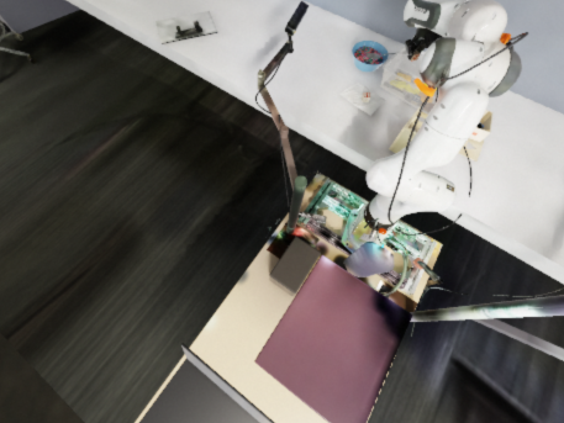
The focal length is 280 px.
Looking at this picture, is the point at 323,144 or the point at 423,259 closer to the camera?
the point at 423,259

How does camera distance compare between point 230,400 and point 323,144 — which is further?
point 323,144

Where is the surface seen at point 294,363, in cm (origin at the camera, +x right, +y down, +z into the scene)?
(3.6, 46.9, 88.5)

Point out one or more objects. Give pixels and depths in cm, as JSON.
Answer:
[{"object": "blue bowl", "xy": [379, 48], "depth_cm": 135.1}, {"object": "dark grey box", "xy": [285, 271], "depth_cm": 97.7}, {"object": "laptop", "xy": [188, 398], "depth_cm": 89.1}]

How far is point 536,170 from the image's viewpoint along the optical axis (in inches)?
46.08

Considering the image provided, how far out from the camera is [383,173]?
0.793 metres

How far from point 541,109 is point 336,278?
1.290m

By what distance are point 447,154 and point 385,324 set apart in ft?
1.900

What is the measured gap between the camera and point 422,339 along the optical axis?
1.896 metres

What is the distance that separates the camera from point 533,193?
3.705ft

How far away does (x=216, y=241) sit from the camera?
82.01 inches

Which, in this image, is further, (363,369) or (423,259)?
(423,259)

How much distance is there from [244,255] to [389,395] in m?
1.262

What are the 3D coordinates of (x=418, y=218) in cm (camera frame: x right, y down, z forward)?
(108.2, 5.0, 222.4)

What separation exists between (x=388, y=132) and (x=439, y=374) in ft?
5.239

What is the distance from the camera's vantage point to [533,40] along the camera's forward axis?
3.750ft

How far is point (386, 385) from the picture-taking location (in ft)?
5.870

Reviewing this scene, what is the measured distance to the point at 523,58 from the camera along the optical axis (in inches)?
47.65
